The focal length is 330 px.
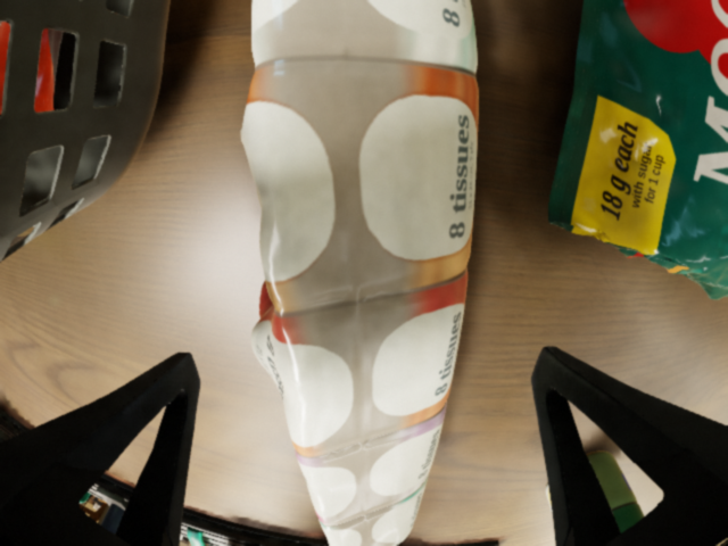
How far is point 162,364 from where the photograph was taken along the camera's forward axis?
81 millimetres

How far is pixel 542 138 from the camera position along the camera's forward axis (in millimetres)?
116

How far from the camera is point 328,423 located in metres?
0.09

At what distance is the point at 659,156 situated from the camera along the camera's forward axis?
0.08 metres

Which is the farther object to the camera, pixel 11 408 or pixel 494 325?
pixel 11 408

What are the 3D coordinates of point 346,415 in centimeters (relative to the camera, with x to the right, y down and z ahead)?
(-0.5, 4.1, 9.0)

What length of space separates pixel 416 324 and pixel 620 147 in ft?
0.32

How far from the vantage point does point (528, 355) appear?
158 millimetres

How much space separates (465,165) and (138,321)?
0.618 ft

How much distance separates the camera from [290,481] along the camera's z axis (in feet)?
0.71

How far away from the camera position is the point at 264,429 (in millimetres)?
191

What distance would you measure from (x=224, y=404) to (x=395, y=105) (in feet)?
0.63

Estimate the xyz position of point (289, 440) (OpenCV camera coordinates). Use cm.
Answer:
(-4.8, 10.9, 19.4)

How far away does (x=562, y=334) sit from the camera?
0.500 ft

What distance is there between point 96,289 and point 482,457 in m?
0.27

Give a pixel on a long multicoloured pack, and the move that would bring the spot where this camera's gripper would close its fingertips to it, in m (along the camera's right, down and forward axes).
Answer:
(389,250), offset (0.005, -0.037, -0.019)

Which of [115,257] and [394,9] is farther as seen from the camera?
[115,257]
